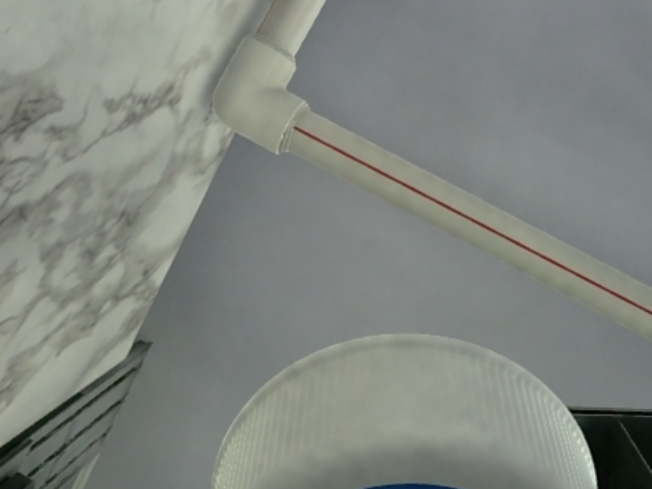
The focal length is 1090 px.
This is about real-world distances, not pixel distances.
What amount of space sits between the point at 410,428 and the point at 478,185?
2.264 ft

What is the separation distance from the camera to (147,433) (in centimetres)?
84.0

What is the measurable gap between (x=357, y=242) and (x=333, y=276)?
0.102ft

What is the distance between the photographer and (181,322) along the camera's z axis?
0.817 meters

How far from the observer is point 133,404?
2.747 ft

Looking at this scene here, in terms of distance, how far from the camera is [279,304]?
79.8 centimetres

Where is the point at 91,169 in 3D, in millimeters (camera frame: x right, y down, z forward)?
(-105, -34, 490)

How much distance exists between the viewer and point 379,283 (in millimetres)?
780

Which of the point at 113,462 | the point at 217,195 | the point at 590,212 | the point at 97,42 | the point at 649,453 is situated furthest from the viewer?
the point at 113,462

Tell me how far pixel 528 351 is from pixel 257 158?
0.237 metres

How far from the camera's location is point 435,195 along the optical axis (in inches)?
22.85

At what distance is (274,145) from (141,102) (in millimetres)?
104

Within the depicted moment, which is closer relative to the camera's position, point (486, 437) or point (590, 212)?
point (486, 437)

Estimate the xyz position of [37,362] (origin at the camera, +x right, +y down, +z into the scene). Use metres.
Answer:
(-0.148, 0.061, 0.565)

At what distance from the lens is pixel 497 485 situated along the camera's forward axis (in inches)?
2.75

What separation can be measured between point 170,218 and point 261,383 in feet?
0.628

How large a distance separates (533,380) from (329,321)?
0.712 m

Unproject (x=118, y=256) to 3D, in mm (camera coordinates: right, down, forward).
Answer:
(-114, 7, 603)

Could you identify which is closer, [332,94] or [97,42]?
[97,42]

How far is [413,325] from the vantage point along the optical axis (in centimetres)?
78.0

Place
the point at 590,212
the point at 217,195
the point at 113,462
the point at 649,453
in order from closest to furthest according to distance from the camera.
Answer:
the point at 649,453 < the point at 590,212 < the point at 217,195 < the point at 113,462

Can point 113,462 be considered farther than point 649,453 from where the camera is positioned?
Yes

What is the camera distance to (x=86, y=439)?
0.778m
